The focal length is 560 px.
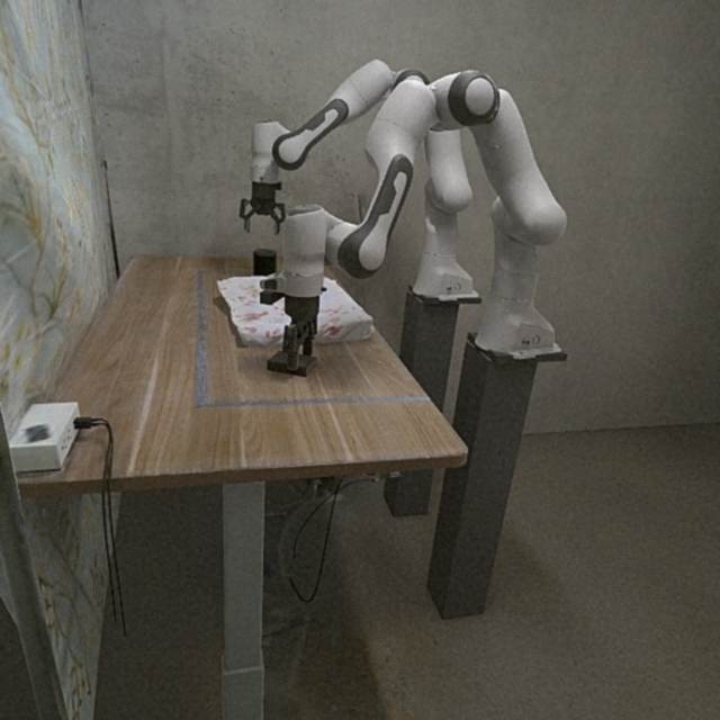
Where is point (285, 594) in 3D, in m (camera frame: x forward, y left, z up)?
(1.790, 0.238, -0.746)

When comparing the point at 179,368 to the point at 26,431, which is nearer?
the point at 26,431

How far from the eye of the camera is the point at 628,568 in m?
2.03

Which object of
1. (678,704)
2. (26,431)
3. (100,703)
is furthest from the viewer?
(678,704)

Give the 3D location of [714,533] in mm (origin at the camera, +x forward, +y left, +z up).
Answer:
(2261, -1427, -699)

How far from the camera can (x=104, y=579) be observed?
4.147 ft

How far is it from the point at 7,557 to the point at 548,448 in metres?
2.54

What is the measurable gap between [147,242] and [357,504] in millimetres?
1299

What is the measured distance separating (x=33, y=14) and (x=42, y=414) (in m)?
0.62

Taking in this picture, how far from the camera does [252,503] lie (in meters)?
0.96

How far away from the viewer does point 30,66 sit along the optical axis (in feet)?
2.66

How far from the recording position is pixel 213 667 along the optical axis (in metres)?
1.53

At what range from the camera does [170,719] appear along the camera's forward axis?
1392 millimetres

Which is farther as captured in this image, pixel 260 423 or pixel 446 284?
pixel 446 284

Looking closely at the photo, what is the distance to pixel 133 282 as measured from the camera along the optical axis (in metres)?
1.79

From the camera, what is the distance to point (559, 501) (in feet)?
7.82

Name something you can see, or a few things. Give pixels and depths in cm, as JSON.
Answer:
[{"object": "flat black package", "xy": [308, 367], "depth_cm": 123.4}, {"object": "white box", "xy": [29, 443], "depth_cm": 82.1}]

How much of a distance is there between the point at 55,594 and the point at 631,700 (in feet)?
4.89
